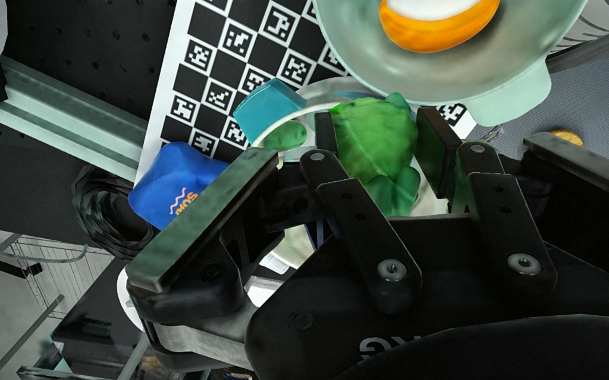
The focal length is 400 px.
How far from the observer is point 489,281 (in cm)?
8.0

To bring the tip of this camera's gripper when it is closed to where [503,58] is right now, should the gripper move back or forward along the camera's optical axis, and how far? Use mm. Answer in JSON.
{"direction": "forward", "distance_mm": 31}

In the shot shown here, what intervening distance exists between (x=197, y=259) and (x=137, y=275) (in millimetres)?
13

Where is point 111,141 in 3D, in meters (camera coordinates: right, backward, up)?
(-0.153, -0.316, 0.039)

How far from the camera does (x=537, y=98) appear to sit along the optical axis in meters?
0.193

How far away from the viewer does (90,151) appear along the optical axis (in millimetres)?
326

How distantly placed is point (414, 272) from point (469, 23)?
6.38 inches

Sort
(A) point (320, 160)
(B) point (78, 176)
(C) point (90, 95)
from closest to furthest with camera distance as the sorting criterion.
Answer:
1. (A) point (320, 160)
2. (C) point (90, 95)
3. (B) point (78, 176)

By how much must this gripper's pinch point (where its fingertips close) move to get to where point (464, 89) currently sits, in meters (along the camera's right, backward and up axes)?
(0.052, -0.031, 0.026)

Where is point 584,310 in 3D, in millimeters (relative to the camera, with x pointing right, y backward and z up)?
(54, -76, -23)

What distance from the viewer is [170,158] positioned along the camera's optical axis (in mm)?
272

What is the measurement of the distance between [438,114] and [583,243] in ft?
0.224

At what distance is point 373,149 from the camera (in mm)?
157

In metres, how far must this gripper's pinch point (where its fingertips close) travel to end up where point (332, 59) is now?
0.091

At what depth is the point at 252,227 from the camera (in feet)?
0.428

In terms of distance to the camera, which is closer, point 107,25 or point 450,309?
point 450,309

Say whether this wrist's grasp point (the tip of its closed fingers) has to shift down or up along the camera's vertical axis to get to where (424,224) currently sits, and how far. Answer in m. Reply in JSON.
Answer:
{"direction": "down", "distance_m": 0.034}

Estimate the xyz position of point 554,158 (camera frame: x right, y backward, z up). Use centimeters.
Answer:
(7.3, -11.5, 0.9)

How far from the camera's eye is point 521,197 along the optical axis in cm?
9.6

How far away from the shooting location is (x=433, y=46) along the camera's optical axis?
0.203 metres

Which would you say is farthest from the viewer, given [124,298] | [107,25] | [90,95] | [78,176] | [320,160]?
[124,298]

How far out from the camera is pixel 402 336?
7.3cm

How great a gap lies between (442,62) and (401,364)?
0.691ft

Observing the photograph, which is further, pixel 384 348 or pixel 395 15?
pixel 395 15

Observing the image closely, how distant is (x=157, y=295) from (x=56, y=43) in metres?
0.329

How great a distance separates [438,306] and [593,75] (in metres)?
0.635

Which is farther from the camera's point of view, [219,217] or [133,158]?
[133,158]
